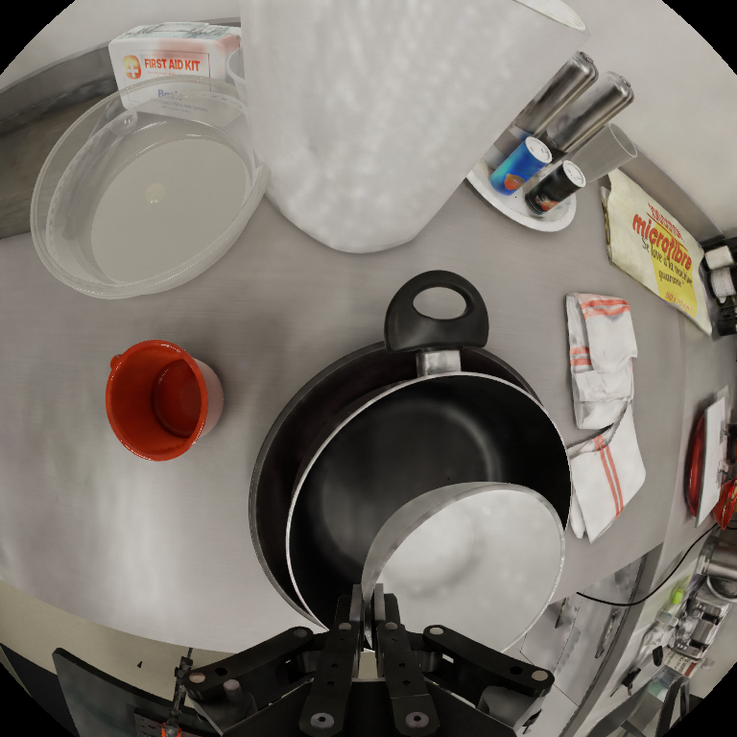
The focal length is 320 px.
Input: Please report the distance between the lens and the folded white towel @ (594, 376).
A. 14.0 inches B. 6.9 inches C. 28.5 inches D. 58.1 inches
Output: A.
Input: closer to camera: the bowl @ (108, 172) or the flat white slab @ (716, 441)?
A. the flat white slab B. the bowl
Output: B.
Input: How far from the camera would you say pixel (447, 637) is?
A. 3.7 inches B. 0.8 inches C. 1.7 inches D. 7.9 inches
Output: A.
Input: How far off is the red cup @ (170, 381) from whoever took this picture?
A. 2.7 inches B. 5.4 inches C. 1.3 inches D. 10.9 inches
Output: D.
